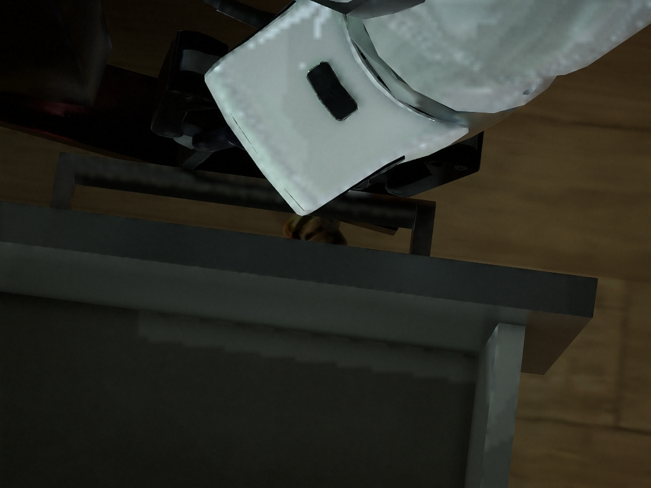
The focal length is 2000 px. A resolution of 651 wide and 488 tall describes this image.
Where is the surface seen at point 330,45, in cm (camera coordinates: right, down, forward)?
(0.2, -7.0, 70.5)

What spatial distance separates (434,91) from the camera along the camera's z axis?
0.69m

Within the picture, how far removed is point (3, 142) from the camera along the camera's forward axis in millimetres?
1760

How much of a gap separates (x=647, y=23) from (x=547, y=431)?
1103mm

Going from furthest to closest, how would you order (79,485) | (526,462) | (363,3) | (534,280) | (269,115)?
1. (526,462)
2. (79,485)
3. (534,280)
4. (269,115)
5. (363,3)

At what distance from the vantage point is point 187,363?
3.135ft

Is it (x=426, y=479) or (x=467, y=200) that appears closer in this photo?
(x=426, y=479)

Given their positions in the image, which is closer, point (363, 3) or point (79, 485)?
point (363, 3)

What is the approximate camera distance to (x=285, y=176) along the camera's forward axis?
0.70 metres

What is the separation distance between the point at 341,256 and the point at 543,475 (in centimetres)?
89.5

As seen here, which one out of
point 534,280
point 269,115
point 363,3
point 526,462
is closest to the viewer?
point 363,3

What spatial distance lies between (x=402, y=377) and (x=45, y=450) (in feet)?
0.57

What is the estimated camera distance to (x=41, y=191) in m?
1.75

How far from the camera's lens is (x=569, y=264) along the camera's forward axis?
5.741 ft

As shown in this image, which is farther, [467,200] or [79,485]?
[467,200]

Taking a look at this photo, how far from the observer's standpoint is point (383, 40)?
689mm

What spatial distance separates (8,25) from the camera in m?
1.45

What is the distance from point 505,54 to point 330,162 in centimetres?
8.3

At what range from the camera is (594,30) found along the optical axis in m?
0.63

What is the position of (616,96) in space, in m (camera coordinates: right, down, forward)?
(0.260, -0.132, 1.786)

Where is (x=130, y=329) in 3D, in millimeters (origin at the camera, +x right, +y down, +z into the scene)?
(-94, 41, 958)

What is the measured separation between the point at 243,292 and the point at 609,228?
916mm

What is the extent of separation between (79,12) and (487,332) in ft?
2.15
